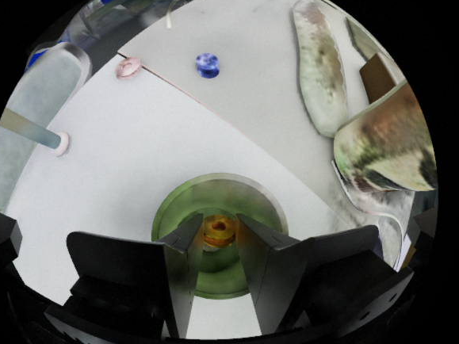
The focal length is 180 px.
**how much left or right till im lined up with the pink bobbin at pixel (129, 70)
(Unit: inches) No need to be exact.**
Roughly 4 in left for the pink bobbin at pixel (129, 70).

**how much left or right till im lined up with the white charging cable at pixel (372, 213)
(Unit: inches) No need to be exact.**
Roughly 8 in right for the white charging cable at pixel (372, 213).

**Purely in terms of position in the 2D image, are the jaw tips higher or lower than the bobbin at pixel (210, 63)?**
In the 2D image, the jaw tips appear lower than the bobbin at pixel (210, 63).

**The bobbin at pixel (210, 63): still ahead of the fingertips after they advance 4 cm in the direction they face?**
yep

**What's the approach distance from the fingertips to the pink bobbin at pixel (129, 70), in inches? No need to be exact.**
4 in.

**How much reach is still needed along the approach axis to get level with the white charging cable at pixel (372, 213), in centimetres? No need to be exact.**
Still 3 cm.

